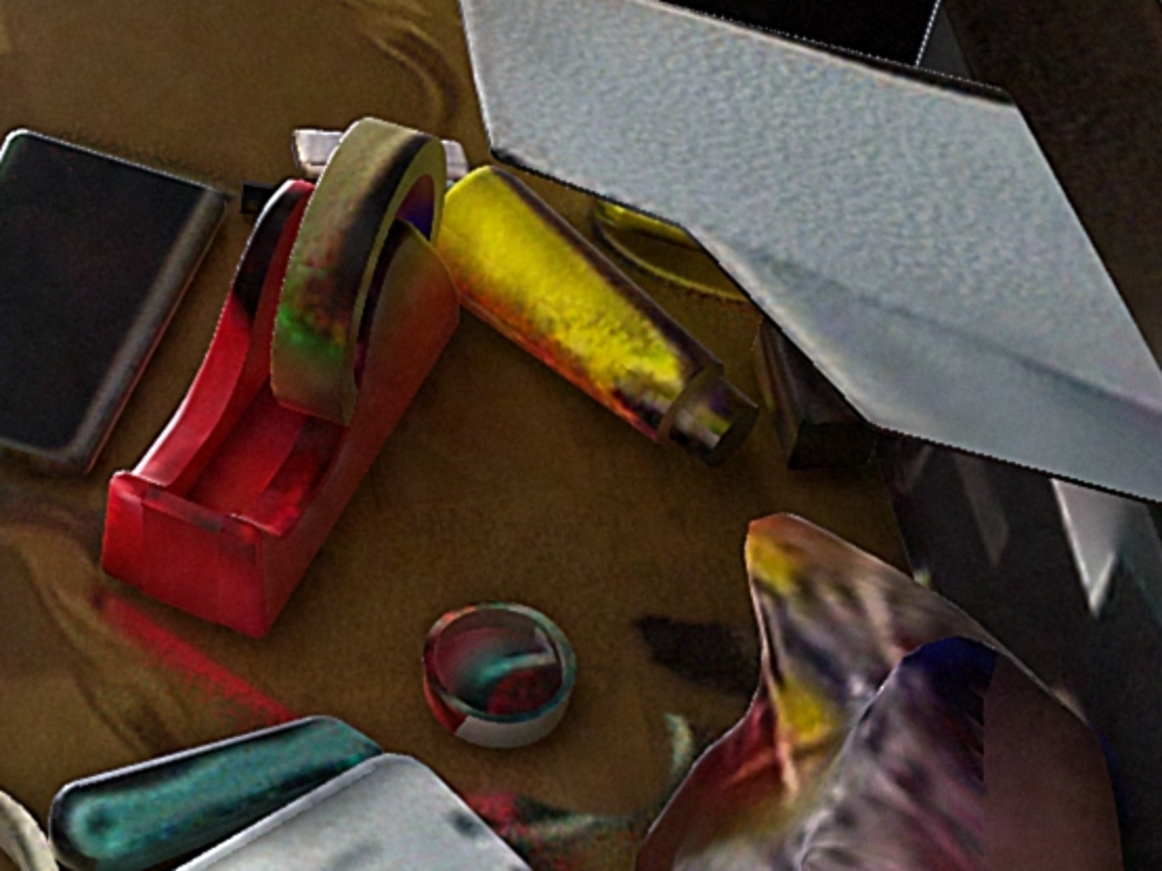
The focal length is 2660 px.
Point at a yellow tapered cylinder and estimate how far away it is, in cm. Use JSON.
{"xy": [517, 259], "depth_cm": 89.6}
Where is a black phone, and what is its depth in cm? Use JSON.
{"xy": [76, 246], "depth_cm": 92.2}
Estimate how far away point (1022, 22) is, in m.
0.817
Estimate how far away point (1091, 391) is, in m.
0.683
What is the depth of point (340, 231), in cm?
79.8
